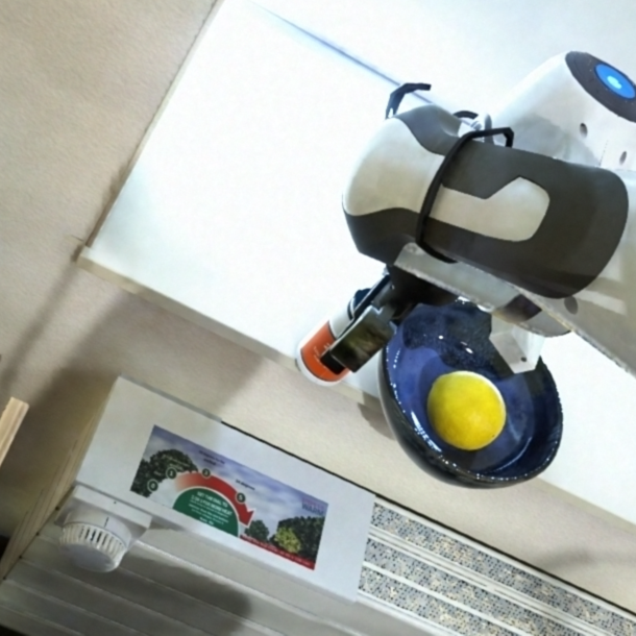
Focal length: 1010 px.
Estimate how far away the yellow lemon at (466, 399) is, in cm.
90.6
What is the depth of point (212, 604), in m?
1.079
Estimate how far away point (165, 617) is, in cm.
113.3
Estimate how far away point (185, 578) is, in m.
1.046
